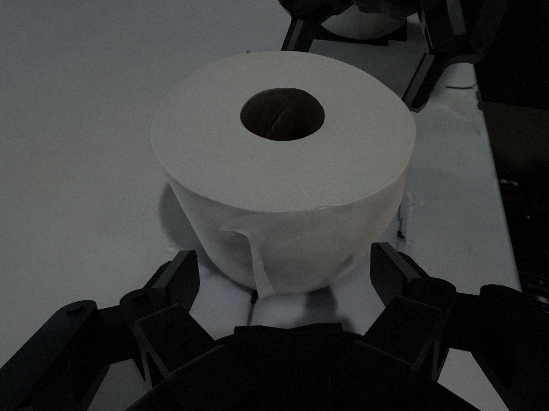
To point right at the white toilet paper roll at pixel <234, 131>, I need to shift twenty-five millimetres left and sixty-three millimetres up.
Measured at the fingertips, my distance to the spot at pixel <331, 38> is three hundred sixty-three millimetres.
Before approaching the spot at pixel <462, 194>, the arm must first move one hundred fifty-five millimetres right and nine millimetres up.
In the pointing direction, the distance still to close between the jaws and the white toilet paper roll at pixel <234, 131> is fifteen millimetres.
